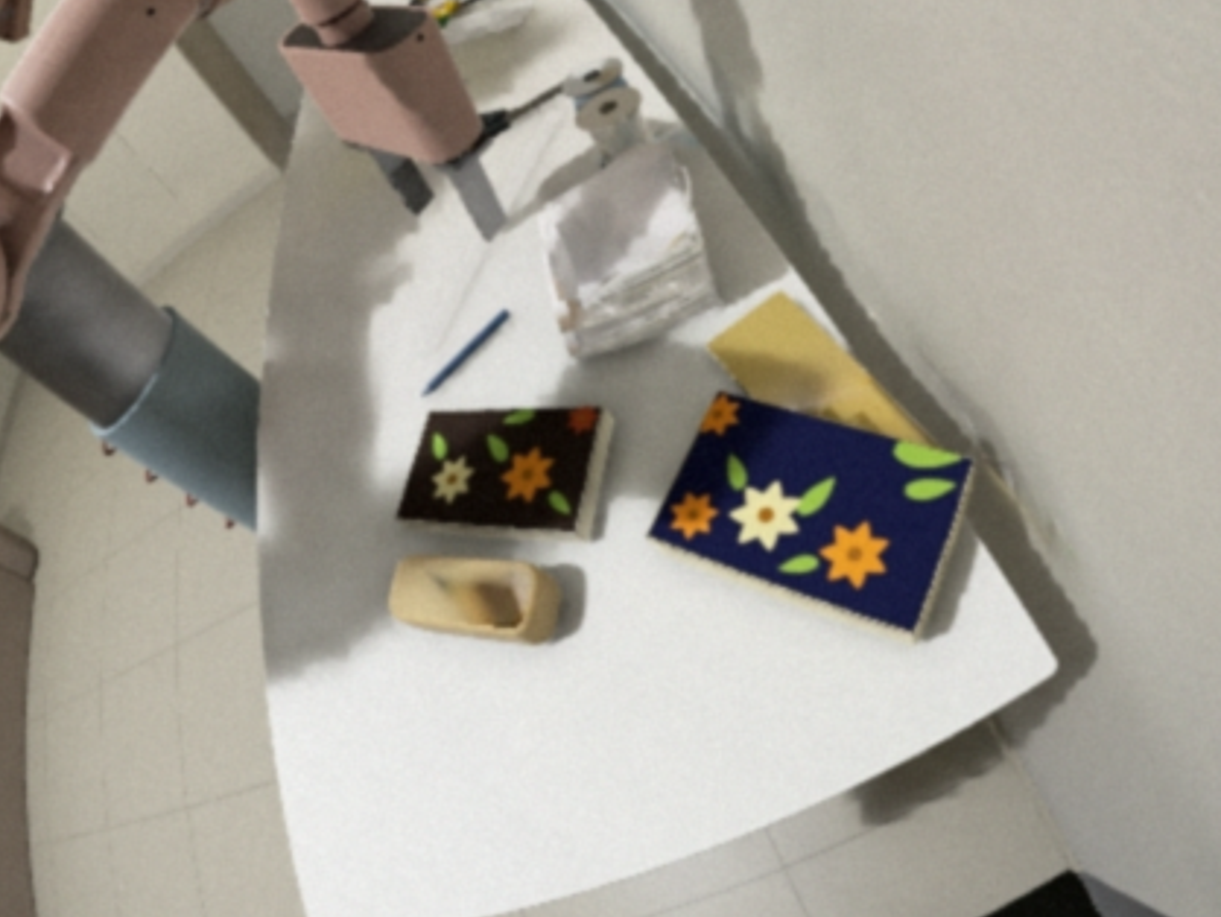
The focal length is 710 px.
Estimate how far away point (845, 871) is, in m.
0.837
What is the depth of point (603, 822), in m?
0.328
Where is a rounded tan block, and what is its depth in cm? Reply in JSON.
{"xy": [442, 594], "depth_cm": 39.5}
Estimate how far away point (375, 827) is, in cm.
35.2
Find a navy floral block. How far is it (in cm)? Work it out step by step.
Position in the image: (813, 512)
Edges: (780, 598), (838, 423)
Span in pixels = √((838 − 780)² + (598 − 423)²) = 184 px
Real span ≈ 10.2 cm
Depth = focal length × real span / span in pixels = 710 × 10.2 / 184 = 39.4 cm
